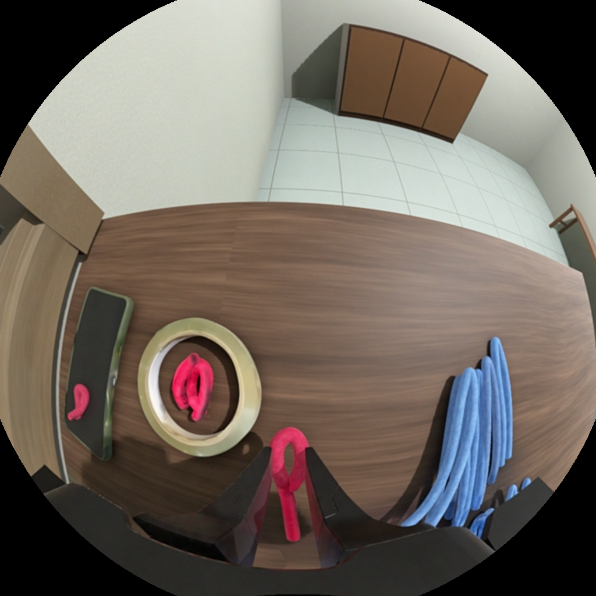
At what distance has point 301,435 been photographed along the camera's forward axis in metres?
0.101

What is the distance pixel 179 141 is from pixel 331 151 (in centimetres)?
125.4

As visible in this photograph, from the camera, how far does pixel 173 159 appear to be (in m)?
0.346

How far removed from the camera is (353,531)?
0.121 ft

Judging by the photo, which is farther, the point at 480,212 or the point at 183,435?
the point at 480,212

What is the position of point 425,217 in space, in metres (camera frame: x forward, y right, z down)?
(1.113, 0.763, -0.482)

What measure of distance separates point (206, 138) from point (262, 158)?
2.586 ft

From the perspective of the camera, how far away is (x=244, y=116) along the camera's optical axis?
2.287 ft

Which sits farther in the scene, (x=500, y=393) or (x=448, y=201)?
(x=448, y=201)

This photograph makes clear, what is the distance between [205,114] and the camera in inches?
16.16

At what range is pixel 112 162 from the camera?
194 millimetres

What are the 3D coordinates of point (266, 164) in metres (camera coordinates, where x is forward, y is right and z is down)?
(1.233, -0.203, -0.855)

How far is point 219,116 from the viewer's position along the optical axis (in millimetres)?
484

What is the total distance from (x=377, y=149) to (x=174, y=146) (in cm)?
150.5

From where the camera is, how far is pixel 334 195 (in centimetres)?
114.3

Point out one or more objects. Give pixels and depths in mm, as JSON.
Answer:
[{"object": "looped pink pipe cleaner", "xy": [279, 475], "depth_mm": 89}, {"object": "long doubled pipe cleaner", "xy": [503, 373], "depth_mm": 139}, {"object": "black phone", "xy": [107, 326], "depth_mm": 148}]

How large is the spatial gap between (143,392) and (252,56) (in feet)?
4.152
